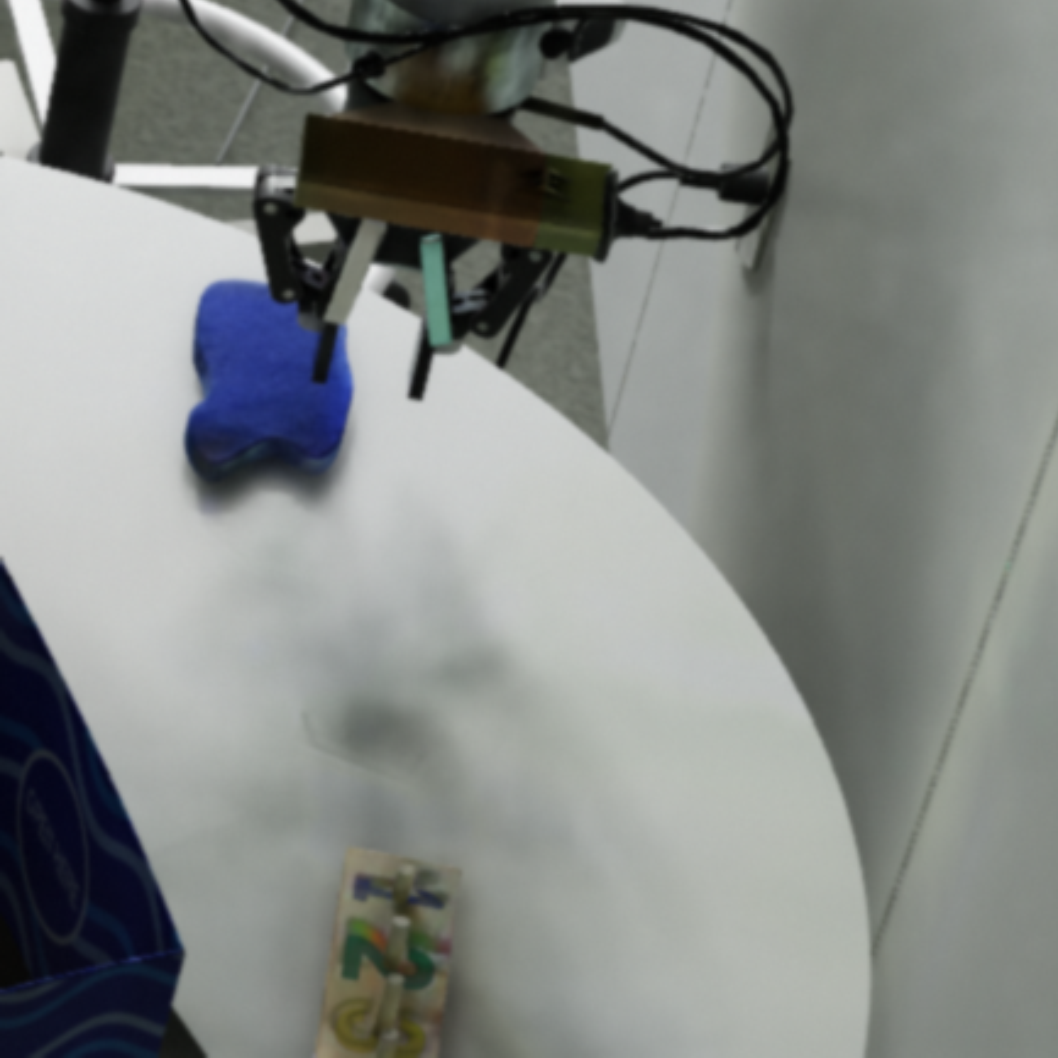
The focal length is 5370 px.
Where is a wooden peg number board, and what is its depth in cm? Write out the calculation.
Position in the image: (392, 900)
Endpoints: (330, 951), (449, 968)
Size in pixels = √((449 − 330)² + (968 − 951)²) = 120 px
Actual size ≈ 5.0 cm
Depth = focal length × actual size / size in pixels = 5370 × 5.0 / 120 = 223.8 cm
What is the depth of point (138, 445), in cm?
244.5
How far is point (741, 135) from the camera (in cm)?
388.5
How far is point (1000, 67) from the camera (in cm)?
317.9
